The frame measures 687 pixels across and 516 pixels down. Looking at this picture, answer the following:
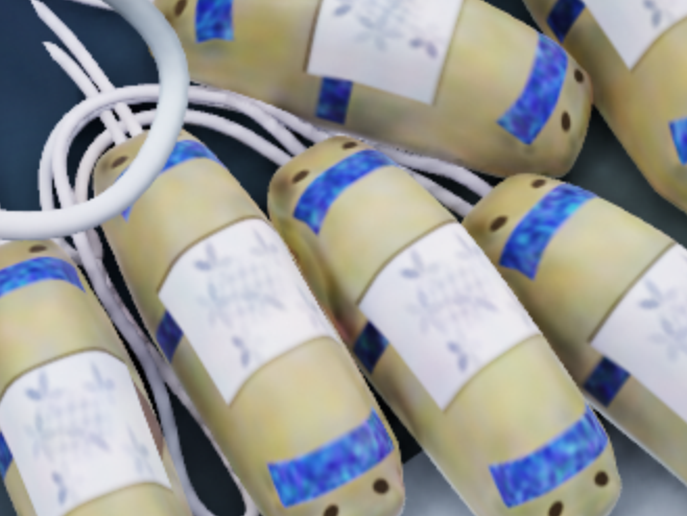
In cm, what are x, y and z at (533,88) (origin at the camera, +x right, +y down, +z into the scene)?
(3.7, -3.3, 37.8)

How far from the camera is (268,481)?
0.352 meters

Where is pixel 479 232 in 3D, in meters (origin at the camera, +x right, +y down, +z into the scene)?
(0.026, -0.005, 0.374)

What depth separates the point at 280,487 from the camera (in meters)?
0.350

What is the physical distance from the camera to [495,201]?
1.232ft

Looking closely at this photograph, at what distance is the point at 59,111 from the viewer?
0.397 m

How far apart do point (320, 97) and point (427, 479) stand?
0.078 meters

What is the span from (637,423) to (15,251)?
12.1 centimetres

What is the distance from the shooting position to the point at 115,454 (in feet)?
1.092

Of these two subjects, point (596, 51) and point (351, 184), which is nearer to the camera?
point (351, 184)

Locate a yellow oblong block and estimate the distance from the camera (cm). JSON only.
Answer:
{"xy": [619, 9], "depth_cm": 38.2}

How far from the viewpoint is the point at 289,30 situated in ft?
1.227

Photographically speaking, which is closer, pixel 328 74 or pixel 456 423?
pixel 456 423

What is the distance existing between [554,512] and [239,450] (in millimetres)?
58

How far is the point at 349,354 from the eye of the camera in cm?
36.5

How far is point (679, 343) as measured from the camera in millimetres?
349

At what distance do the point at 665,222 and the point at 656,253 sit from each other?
44 millimetres
